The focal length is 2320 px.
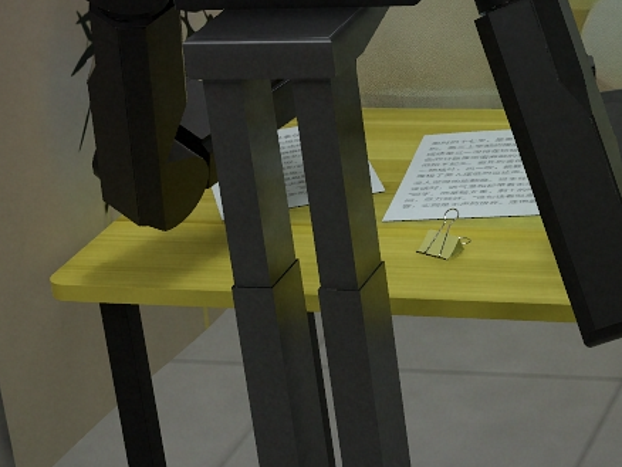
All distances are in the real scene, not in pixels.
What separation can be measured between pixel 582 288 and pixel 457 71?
0.965 meters

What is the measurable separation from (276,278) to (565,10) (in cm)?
39.9

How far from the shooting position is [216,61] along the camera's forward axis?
224.8 centimetres

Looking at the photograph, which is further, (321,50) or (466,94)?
(466,94)

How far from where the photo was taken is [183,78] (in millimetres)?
2551

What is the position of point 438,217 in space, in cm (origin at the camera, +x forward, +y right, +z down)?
(278.7, 15.2, -1.9)

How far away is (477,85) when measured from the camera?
3139 mm

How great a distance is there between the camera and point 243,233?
232.6 centimetres

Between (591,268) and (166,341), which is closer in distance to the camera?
(591,268)

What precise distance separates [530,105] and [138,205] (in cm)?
60.5

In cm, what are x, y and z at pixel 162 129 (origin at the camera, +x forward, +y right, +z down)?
(257.3, -16.4, -11.5)

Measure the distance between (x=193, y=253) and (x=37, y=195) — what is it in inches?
7.84

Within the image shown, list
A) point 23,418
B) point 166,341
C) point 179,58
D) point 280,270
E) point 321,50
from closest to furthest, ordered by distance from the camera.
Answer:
point 321,50 < point 280,270 < point 179,58 < point 23,418 < point 166,341

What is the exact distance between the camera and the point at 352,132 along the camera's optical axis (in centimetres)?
228.3

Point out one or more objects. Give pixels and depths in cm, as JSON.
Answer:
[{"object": "yellow binder clip", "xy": [445, 244], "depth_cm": 267.9}]

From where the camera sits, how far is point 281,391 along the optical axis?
7.812ft

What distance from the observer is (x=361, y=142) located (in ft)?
7.562

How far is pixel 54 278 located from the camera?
2771 mm
